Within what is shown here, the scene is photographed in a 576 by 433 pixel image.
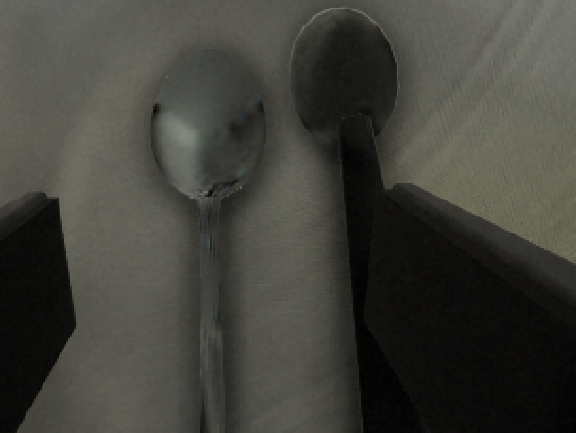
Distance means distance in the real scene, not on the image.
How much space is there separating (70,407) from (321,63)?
0.13 meters

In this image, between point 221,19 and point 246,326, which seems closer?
point 246,326

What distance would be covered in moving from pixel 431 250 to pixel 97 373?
101mm

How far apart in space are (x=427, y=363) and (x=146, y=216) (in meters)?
0.10

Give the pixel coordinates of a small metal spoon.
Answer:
(227,146)

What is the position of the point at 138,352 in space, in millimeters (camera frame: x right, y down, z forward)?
(-44, 40, 126)

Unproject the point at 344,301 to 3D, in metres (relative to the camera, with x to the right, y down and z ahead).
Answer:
(0.015, 0.026, 0.139)

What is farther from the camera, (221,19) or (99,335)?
(221,19)

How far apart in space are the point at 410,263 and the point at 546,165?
0.349 feet

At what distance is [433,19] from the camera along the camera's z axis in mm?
172

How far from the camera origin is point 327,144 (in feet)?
0.49

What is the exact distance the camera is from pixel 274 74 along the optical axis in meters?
0.16

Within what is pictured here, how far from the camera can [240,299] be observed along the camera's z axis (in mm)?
135

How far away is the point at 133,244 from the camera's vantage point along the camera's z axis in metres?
0.14

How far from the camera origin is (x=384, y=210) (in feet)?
0.28

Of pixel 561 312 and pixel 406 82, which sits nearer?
pixel 561 312

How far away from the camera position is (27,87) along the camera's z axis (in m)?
0.13

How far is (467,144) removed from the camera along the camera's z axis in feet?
0.52
